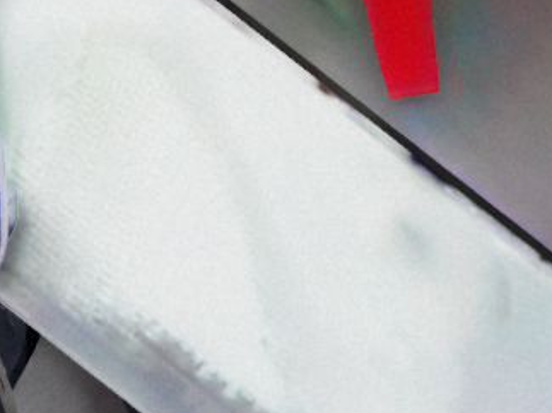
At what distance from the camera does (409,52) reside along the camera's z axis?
0.891ft

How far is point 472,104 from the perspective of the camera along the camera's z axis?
272 millimetres

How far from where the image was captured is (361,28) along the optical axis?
27.8cm

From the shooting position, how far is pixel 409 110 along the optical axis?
27.3cm

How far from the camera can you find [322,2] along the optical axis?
27.9cm

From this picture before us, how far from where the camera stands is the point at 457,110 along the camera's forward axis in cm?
27.2

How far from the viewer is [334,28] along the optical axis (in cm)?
27.8

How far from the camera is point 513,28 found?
274 millimetres
